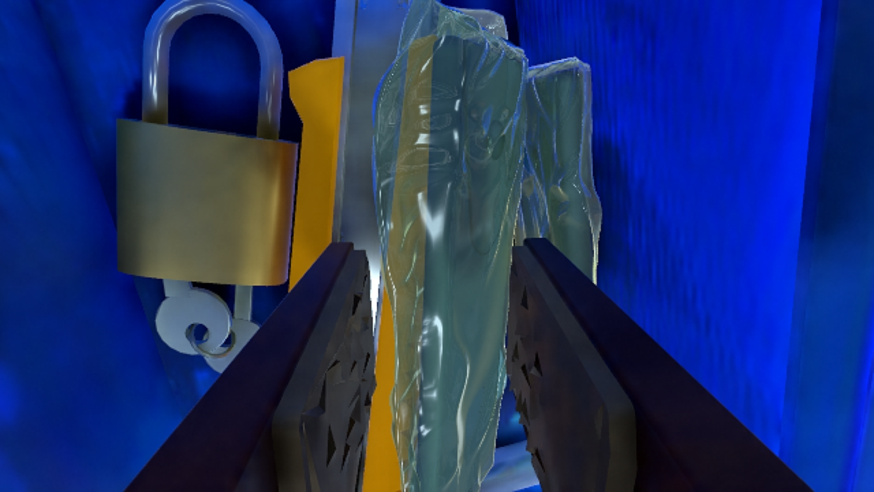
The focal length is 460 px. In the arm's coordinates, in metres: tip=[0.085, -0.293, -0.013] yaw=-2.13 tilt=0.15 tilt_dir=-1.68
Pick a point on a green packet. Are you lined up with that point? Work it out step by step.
Green packet: at (456, 313)
Where the gripper would land: (433, 298)
Offset right in the picture: about 0.005 m
Offset up in the picture: about -0.004 m
Picture right, in the arm's axes = (cos(yaw), sin(yaw)) = (cos(-2.13), sin(-2.13)) = (-0.531, -0.848)
Picture up, in the arm's axes = (-sin(yaw), cos(yaw)) = (0.848, -0.531)
Move = offset right * picture right + offset up * picture up = 0.005 * (-0.531, -0.848) + (-0.004) * (0.848, -0.531) = (-0.006, -0.002) m
New position = tip + move = (0.085, -0.293) + (-0.006, -0.002) = (0.079, -0.295) m
Distance to move = sqrt((-0.006)^2 + (-0.002)^2) = 0.006 m
Lined up (within 0.02 m)? 0.006 < 0.02, so yes
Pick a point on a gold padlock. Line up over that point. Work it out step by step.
Gold padlock: at (238, 204)
Where the gripper would land: (433, 298)
Offset right in the picture: about -0.036 m
Offset up in the picture: about 0.014 m
Picture right, in the arm's axes = (cos(yaw), sin(yaw)) = (cos(-2.13), sin(-2.13)) = (-0.531, -0.848)
Picture up, in the arm's axes = (-sin(yaw), cos(yaw)) = (0.848, -0.531)
Move = offset right * picture right + offset up * picture up = -0.036 * (-0.531, -0.848) + 0.014 * (0.848, -0.531) = (0.031, 0.023) m
New position = tip + move = (0.085, -0.293) + (0.031, 0.023) = (0.116, -0.270) m
Distance to move = sqrt(0.031^2 + 0.023^2) = 0.039 m
Already lined up (within 0.02 m)? 0.039 >= 0.02, so no
